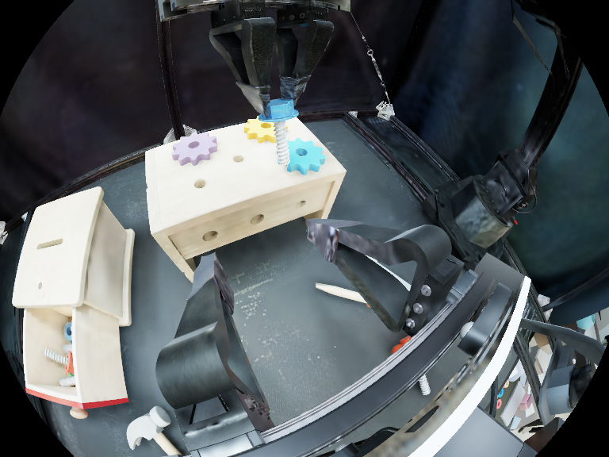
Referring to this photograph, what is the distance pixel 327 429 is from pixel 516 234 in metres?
0.69

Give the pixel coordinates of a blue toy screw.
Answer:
(282,110)

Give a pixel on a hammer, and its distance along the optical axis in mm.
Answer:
(150, 428), 132 mm

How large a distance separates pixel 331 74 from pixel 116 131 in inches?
19.54

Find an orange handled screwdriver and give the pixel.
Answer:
[353,293]

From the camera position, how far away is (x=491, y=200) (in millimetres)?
304

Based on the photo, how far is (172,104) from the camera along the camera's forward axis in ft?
1.05

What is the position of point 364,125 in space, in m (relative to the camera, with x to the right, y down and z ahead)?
(0.155, -0.266, 0.523)

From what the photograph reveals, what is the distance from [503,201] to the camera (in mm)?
281

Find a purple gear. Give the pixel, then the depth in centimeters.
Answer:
(183,156), 20.0 centimeters

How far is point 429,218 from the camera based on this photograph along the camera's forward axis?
0.41 m

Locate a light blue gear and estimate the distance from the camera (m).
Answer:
[314, 153], 0.230 m

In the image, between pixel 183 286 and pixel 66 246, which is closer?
pixel 66 246

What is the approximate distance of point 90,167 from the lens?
1.017ft

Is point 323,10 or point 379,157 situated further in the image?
point 379,157

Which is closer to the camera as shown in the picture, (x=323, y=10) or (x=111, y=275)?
(x=323, y=10)

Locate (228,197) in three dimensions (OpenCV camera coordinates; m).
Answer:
(-0.068, -0.027, 0.192)

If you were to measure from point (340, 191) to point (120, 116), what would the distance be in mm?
452

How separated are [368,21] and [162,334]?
2.317ft

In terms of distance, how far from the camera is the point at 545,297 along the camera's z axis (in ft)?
1.00

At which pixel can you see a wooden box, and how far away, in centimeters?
[80, 242], 15.2 centimeters

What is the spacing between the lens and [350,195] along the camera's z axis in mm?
398

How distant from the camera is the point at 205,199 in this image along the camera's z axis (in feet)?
0.61
